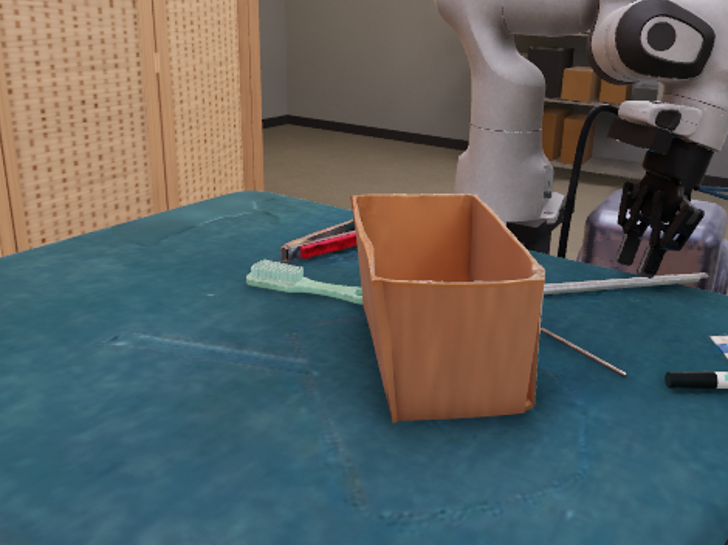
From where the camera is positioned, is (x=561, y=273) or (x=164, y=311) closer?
(x=164, y=311)

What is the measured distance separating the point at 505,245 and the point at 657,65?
29.7 cm

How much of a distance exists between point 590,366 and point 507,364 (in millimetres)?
145

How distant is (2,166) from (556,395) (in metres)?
1.141

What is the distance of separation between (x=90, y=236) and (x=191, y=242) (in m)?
0.142

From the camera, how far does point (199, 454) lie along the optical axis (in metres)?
0.534

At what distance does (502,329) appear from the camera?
52.6 cm

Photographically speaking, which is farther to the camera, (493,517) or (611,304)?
(611,304)

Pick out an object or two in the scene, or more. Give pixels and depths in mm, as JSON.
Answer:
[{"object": "cardboard box", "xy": [451, 294], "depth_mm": 507}, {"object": "long thin strip", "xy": [649, 282], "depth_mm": 815}, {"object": "light green brush", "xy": [262, 276], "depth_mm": 821}]

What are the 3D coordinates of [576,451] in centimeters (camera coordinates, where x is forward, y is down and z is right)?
(52.5, 14.1, 16.9)

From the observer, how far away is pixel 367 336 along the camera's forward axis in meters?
0.703

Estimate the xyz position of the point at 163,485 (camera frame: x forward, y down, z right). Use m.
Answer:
(0.503, 0.147, -0.137)

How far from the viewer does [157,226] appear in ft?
3.349

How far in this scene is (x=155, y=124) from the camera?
160.8 cm

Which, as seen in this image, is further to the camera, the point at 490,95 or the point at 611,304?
the point at 490,95

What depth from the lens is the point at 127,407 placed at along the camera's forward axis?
592mm

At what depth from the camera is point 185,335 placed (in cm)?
70.9

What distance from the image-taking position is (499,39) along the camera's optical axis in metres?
0.929
